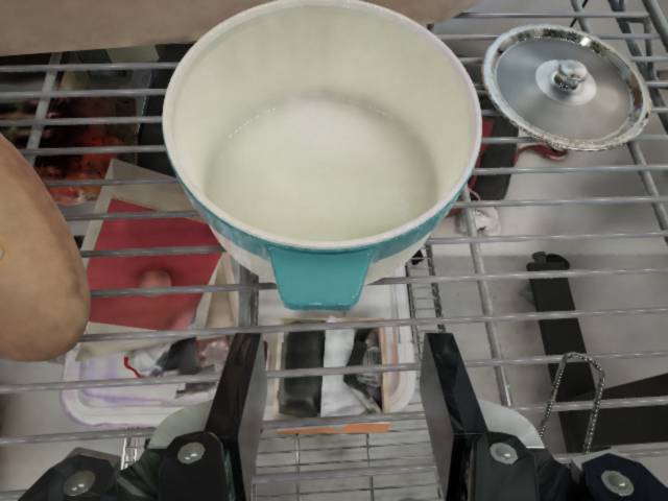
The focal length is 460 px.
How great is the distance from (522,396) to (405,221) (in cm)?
80.1

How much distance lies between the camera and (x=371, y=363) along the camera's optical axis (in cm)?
54.7

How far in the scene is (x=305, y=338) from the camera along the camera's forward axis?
55.5 centimetres

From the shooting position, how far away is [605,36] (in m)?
0.292

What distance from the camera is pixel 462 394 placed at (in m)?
0.105

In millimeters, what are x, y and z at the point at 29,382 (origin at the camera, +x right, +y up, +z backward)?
(-578, -251, -872)

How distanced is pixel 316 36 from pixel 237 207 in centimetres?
9.1

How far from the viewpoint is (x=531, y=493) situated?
0.262 ft

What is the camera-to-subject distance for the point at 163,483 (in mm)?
81

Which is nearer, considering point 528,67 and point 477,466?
point 477,466

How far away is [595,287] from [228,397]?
41.99 inches

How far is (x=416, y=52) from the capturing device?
210 millimetres

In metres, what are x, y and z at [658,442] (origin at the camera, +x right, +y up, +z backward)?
(0.428, -0.253, -0.606)

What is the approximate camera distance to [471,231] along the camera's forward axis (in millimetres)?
232

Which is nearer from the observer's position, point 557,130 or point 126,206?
point 557,130

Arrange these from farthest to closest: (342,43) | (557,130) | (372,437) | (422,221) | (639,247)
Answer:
(639,247), (372,437), (557,130), (342,43), (422,221)

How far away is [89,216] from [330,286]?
140 mm
